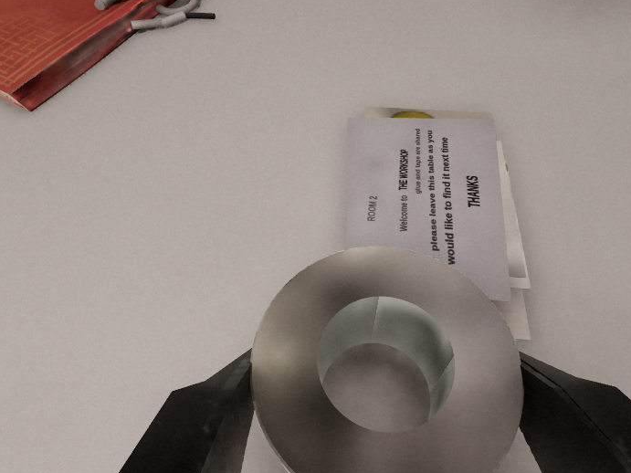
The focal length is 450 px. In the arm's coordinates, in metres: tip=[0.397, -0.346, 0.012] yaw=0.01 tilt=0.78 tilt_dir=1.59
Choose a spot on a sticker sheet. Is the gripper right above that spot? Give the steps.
Sticker sheet: pixel (526, 283)
Going straight down, the gripper lands at: (365, 405)
Offset right in the image ~ 0.068 m
Offset up in the image ~ 0.047 m
Image right, in the arm's axes = (cos(yaw), sin(yaw)) = (cos(0.01), sin(0.01)) = (1.000, 0.010)
Image up, in the arm's axes = (-sin(yaw), cos(yaw)) = (-0.010, 1.000)
Move = offset right * image right + offset up * image up = 0.068 * (1.000, 0.010) + 0.047 * (-0.010, 1.000) = (0.068, 0.048) m
Goal = tip + move = (0.397, -0.346) + (0.068, 0.048) = (0.465, -0.298) m
Length of the move = sqrt(0.068**2 + 0.048**2) = 0.083 m
Lined up (within 0.02 m)? 0.083 >= 0.02, so no
